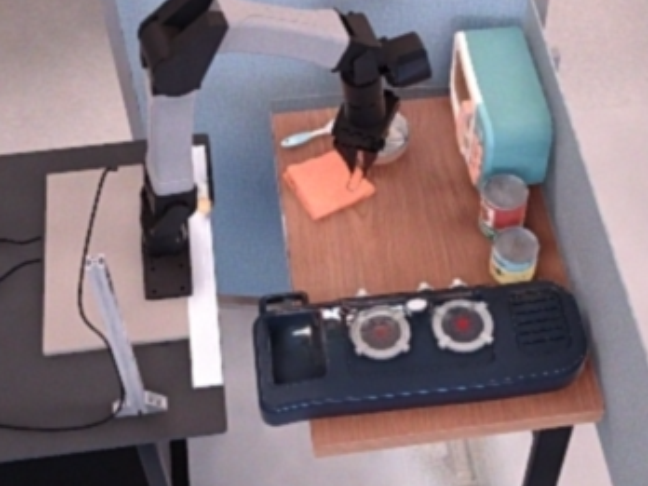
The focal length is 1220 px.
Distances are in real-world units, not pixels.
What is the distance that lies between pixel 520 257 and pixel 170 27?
0.590 metres

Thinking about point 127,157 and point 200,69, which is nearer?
point 200,69

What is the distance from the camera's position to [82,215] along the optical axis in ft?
6.069

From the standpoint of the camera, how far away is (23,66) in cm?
304.2

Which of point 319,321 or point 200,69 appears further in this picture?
point 319,321

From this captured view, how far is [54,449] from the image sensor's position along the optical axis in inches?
64.33

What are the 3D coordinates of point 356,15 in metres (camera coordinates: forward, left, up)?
(1.609, -0.043, 0.301)

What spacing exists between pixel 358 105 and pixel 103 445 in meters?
0.572

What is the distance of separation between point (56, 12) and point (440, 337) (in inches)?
73.45

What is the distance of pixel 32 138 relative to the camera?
9.518ft

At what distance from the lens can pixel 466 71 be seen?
180.1 cm

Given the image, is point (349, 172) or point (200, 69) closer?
point (200, 69)

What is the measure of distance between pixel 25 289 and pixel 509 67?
779 mm

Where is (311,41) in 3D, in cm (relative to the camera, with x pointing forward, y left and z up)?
(155.0, 1.5, 25.6)

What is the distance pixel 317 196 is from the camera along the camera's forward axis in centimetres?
185.1

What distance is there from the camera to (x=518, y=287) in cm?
170.0

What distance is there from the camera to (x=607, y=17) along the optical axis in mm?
3088
